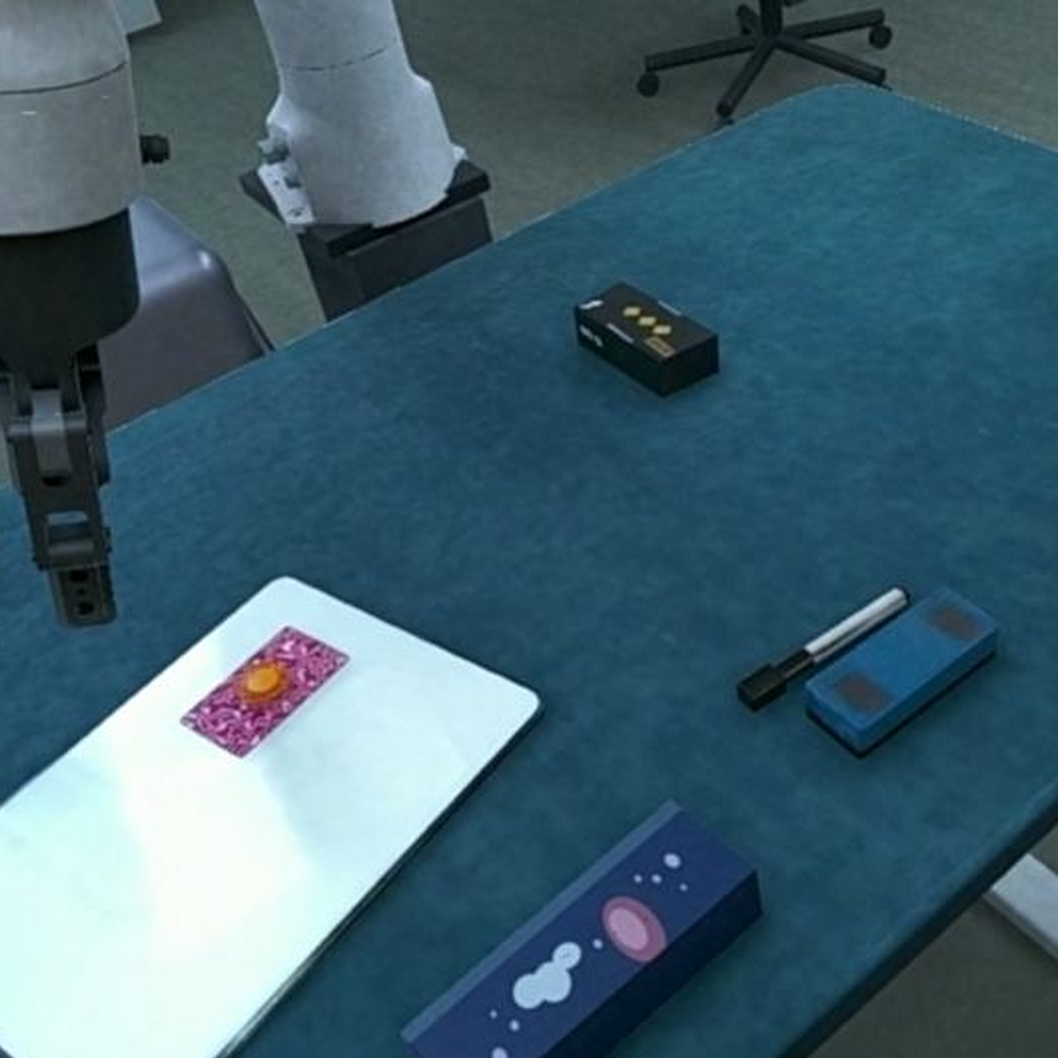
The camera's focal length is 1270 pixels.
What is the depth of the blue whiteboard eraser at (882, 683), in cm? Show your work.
True size ≈ 11.0 cm
Opposite edges: (823, 730), (979, 609)
Apparent size = sqrt((979 - 823)^2 + (730 - 609)^2) = 197 px
Depth = focal length * true size / apparent size = 1270 * 11.0 / 197 = 70.9 cm
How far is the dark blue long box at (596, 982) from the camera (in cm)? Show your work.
True size ≈ 6.6 cm
Opposite edges: (537, 914), (636, 1028)
Apparent size = sqrt((636 - 537)^2 + (1028 - 914)^2) = 151 px
Depth = focal length * true size / apparent size = 1270 * 6.6 / 151 = 55.5 cm
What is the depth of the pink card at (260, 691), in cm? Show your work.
True size ≈ 8.6 cm
Opposite edges: (209, 740), (317, 640)
Apparent size = sqrt((317 - 209)^2 + (740 - 640)^2) = 147 px
Depth = focal length * true size / apparent size = 1270 * 8.6 / 147 = 74.3 cm
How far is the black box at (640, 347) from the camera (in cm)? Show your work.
True size ≈ 5.9 cm
Opposite edges: (626, 374), (664, 305)
Apparent size = sqrt((664 - 626)^2 + (374 - 305)^2) = 79 px
Depth = focal length * true size / apparent size = 1270 * 5.9 / 79 = 94.8 cm
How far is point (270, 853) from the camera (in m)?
0.654
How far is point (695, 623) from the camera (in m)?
0.743
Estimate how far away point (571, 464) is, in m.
0.870
